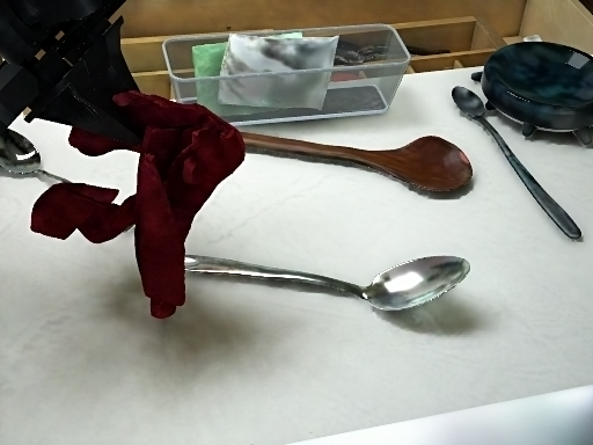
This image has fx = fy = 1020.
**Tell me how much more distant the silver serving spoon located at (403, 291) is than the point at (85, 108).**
11.5 centimetres

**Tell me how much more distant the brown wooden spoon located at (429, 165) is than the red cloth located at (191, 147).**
26.6 centimetres

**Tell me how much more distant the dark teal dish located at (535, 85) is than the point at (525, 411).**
71.5 centimetres

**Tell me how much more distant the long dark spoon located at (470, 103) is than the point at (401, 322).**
22.7 centimetres

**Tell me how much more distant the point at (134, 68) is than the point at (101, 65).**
64.5 centimetres

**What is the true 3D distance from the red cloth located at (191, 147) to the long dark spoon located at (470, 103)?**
42.7 centimetres

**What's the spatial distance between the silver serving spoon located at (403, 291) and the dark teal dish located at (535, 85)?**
32.1 centimetres

